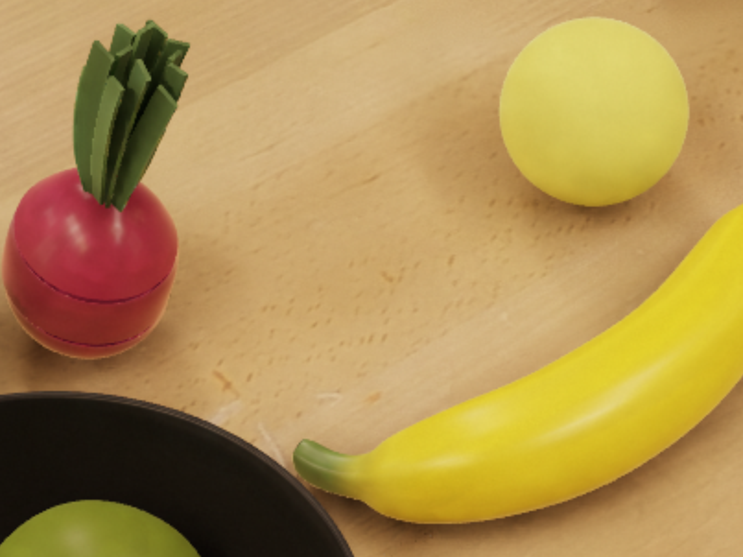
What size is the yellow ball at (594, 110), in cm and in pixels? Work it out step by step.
Real size ≈ 5.9 cm
Edge pixels: (527, 178), (661, 44)
Size in the image = √((661 − 527)² + (178 − 44)²) = 190 px
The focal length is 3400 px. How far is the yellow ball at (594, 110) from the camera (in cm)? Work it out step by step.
Depth = focal length × real size ÷ size in the image = 3400 × 5.9 ÷ 190 = 105.6 cm
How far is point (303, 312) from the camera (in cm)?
104.1
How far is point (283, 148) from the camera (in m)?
1.092
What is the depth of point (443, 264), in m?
1.056
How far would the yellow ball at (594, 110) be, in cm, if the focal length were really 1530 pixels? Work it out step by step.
Depth = focal length × real size ÷ size in the image = 1530 × 5.9 ÷ 190 = 47.5 cm
